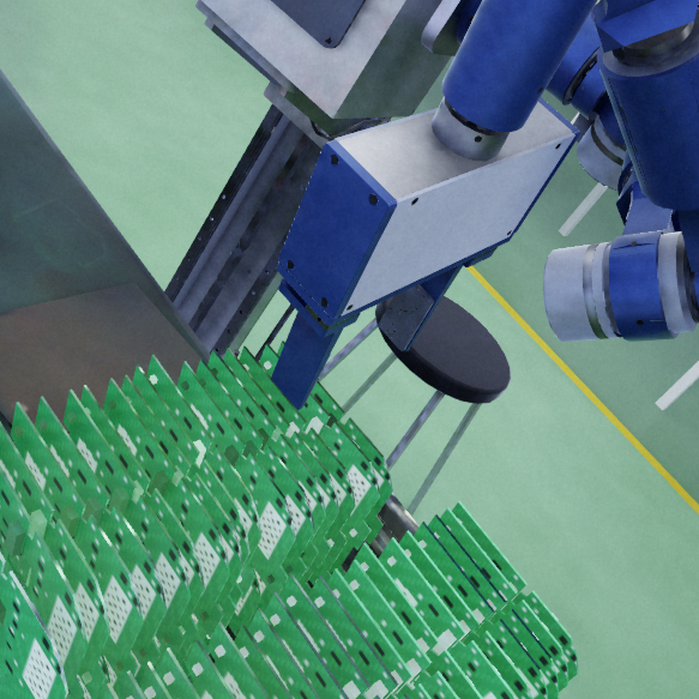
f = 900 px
> Tell me which of the stool seen at x=474, y=378 and the spot at x=389, y=582 sits nearer to the lens.
the spot at x=389, y=582
> Which object lies further away from the lens, the spot at x=371, y=42 or the spot at x=517, y=24?
the spot at x=371, y=42
> Which is closer to where the photo was taken from, the spot at x=278, y=175 or the spot at x=428, y=308?
the spot at x=428, y=308
> What's the range from the camera to the spot at x=425, y=371? (in millimetres)
1733 millimetres
> Please compute the straight-line distance between the spot at x=489, y=572 and the stool seen at x=474, y=378. (in millimetres)
1210 millimetres
> The spot at x=489, y=572 — depth? (in millimetres)
585 millimetres
